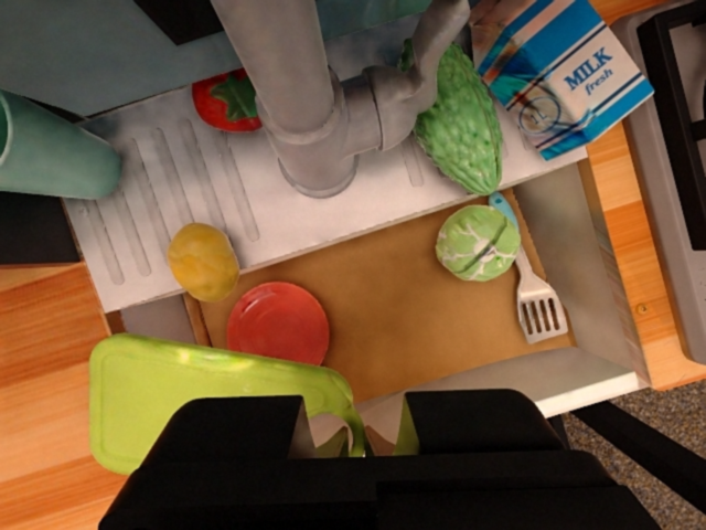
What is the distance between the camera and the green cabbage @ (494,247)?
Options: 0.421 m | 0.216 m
0.216 m
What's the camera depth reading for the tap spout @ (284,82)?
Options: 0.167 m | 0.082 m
0.082 m
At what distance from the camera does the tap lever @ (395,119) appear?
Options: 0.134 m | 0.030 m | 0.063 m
0.134 m
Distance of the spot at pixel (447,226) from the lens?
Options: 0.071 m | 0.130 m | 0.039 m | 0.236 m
0.236 m
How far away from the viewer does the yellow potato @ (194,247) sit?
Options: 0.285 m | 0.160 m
0.160 m
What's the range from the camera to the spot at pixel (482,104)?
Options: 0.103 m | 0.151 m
0.151 m
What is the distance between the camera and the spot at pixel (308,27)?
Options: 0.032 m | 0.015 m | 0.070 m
0.070 m
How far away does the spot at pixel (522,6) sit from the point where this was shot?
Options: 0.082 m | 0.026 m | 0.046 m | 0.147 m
0.147 m
